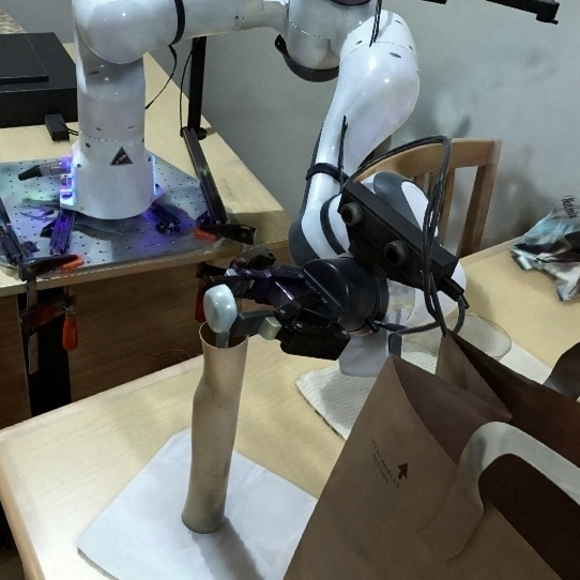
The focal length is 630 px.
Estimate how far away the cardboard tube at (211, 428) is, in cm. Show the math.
Actual size ~ 4.3 cm
Endpoints: (191, 426), (236, 431)
Apparent size = sqrt((236 - 191)**2 + (431 - 426)**2) = 45 px
Depth = focal length * actual size / apparent size = 630 * 4.3 / 45 = 60.2 cm
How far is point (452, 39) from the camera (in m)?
1.685
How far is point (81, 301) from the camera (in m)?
2.185
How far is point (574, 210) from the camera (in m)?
1.170
